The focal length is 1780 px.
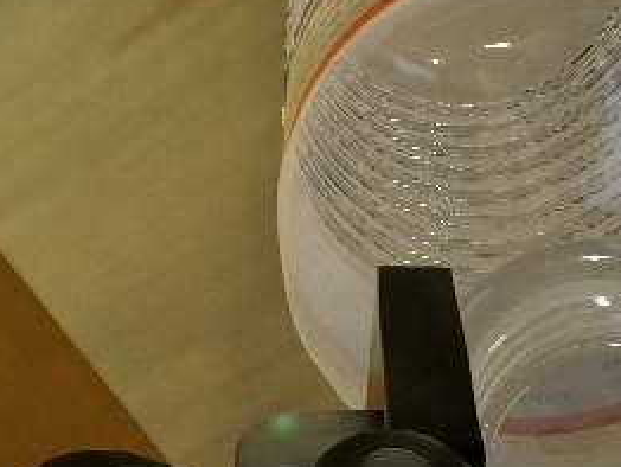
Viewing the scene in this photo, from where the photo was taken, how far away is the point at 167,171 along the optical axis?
1.240 ft

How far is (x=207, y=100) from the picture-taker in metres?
0.37

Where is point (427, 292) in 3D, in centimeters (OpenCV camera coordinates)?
(1.1, 0.5, 16.2)

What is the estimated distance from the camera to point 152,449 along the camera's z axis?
1.43 m

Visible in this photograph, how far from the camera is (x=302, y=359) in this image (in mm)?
395

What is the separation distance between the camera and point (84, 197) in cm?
38.0

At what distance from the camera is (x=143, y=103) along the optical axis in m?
0.37

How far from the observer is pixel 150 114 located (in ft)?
1.22

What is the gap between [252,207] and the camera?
38.1 centimetres

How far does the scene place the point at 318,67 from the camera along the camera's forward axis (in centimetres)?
21.6
